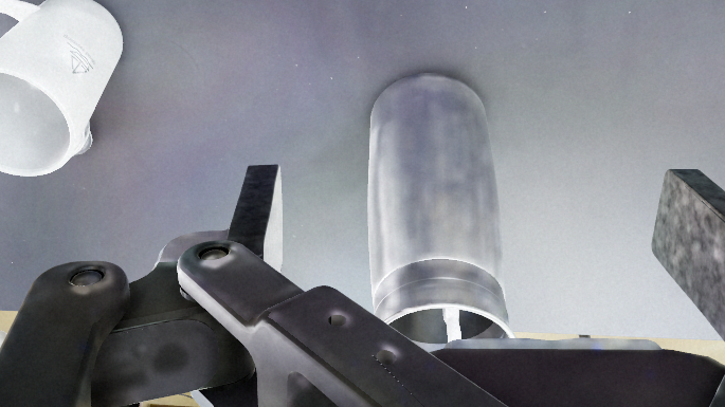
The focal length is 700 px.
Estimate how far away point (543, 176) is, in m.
0.609
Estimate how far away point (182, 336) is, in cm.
10.9
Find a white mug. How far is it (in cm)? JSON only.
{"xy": [47, 53], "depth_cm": 45.7}
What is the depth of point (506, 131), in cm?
58.4
